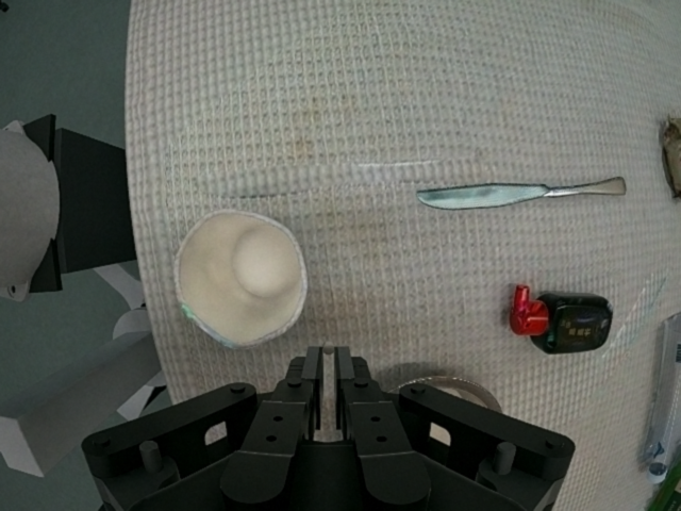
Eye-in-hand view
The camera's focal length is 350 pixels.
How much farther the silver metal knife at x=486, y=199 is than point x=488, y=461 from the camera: 18.3 centimetres.
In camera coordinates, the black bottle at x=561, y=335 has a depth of 23.7 centimetres.
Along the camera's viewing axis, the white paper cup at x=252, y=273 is 25.5 centimetres out.
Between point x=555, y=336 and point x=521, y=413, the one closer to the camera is point x=555, y=336.
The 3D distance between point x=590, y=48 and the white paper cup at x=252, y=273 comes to 39.0 centimetres.
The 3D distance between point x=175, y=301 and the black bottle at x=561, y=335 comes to 31.0 centimetres.
